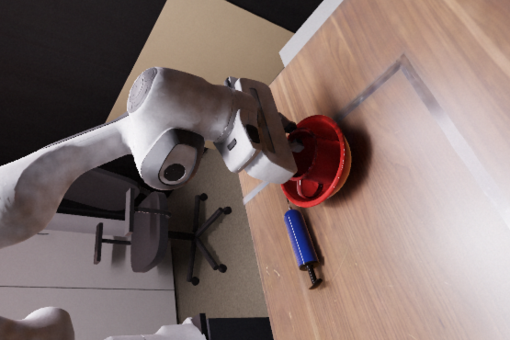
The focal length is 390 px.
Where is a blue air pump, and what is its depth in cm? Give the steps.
Location: (306, 261)
Opposite edges: (290, 209), (316, 288)
Apparent span = √((316 − 290)² + (288 − 209)²) = 83 px
Real span ≈ 14.5 cm
Distance = focal length × real span / apparent span = 390 × 14.5 / 83 = 68.1 cm
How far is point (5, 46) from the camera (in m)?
1.989
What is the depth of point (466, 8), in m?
0.548
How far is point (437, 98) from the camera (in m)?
0.557
